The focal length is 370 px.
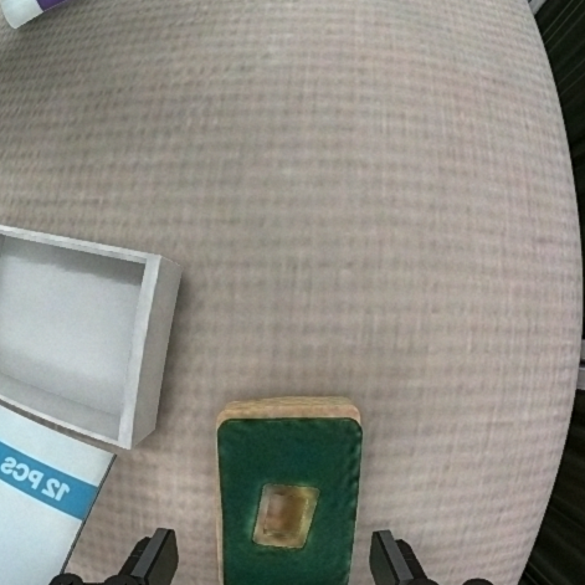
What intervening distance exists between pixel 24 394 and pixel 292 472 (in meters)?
0.149

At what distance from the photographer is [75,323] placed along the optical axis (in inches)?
7.15

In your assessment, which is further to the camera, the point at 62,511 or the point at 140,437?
the point at 140,437

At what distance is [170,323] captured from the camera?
0.182 m

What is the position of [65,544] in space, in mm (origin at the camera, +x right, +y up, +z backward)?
(-91, -103, -104)

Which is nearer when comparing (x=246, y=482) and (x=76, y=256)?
(x=246, y=482)

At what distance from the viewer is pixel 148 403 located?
16.4 cm

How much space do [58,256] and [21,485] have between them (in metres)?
0.128

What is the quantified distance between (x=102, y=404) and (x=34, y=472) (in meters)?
0.059

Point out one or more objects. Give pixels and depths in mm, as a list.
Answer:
- white box [62, 340]: 181 mm

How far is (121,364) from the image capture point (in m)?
0.180

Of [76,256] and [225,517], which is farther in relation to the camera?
[76,256]

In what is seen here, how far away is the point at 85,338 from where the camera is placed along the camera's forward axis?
181 mm

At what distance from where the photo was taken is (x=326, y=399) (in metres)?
0.175

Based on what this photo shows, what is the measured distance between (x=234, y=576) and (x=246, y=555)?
17mm

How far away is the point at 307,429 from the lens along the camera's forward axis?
0.501 ft

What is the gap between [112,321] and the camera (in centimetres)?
18.2

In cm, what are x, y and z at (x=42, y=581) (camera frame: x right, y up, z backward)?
(-9.6, -11.4, -8.8)
